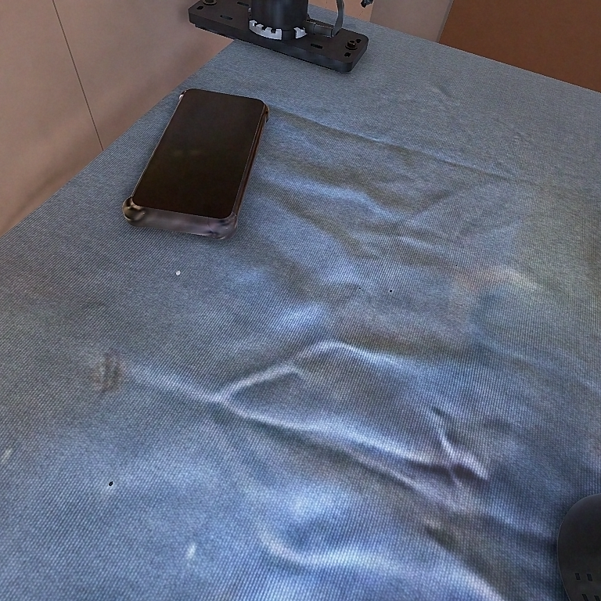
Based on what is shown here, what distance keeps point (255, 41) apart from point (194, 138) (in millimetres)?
193

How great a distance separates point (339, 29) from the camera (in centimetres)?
43.4

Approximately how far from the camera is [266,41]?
447 mm

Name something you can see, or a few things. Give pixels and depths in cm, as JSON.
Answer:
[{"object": "black smartphone", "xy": [165, 194], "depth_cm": 30.0}]

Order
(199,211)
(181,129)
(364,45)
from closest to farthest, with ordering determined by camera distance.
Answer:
(199,211) < (181,129) < (364,45)

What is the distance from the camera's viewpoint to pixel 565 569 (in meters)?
0.20

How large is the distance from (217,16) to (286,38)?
8.7cm

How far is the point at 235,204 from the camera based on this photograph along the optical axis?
30.8 cm

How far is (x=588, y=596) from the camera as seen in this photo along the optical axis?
0.19 metres

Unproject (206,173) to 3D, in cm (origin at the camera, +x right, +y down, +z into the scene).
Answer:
(-7.2, -9.8, 31.7)

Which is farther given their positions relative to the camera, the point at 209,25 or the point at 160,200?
the point at 209,25

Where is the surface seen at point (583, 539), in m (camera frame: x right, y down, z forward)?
(0.134, 0.113, 0.194)

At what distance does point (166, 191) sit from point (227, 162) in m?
0.06

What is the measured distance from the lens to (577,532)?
200mm

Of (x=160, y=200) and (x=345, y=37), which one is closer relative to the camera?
(x=160, y=200)

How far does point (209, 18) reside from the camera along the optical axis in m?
0.45

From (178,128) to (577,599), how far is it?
1.299ft

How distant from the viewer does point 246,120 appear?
357 millimetres
